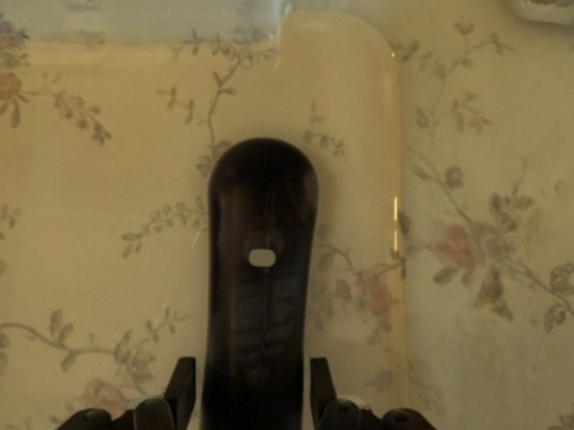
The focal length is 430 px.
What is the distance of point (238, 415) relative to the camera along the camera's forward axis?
0.180 meters

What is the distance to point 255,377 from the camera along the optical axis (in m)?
0.183

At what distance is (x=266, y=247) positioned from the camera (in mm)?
184

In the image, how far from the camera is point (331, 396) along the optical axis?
0.167 meters

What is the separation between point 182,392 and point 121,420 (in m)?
0.024

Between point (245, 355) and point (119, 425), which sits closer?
point (119, 425)

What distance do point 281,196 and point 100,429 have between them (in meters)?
0.104

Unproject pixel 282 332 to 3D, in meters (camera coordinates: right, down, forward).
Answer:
(-0.002, 0.049, 0.189)

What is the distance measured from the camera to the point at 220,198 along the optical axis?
187 millimetres

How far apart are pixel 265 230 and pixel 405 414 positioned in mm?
83

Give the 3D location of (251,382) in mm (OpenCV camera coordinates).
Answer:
(-15, 67, 182)

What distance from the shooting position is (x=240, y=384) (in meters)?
0.182

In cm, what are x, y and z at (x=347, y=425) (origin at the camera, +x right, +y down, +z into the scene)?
(1.9, 6.7, 14.6)

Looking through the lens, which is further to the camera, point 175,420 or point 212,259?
point 212,259

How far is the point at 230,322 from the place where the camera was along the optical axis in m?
0.186

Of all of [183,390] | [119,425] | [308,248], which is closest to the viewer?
[119,425]

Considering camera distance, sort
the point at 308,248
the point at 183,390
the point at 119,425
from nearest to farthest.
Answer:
1. the point at 119,425
2. the point at 183,390
3. the point at 308,248

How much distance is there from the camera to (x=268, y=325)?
7.37 inches

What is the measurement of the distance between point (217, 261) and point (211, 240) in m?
0.010

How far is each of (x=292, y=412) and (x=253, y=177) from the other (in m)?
0.098

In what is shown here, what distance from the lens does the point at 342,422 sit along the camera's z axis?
14.8 centimetres

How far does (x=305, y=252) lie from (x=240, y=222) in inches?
1.27
